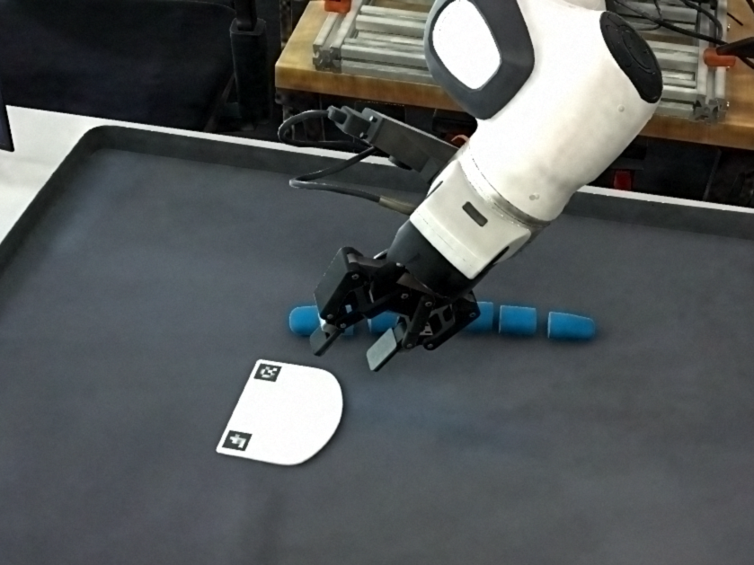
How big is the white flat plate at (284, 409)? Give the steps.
Real size ≈ 9.4 cm
Edges: (237, 404), (338, 424)
Size in pixels = √((338 - 237)² + (424 - 404)²) = 103 px
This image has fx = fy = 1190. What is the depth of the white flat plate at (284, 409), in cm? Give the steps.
Depth = focal length × real size / size in pixels = 1190 × 9.4 / 103 = 108.6 cm
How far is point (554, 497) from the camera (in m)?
0.991
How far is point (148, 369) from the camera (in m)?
1.093
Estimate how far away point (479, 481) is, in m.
1.001
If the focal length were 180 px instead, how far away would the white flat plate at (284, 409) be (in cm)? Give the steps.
Depth = focal length × real size / size in pixels = 180 × 9.4 / 103 = 16.4 cm
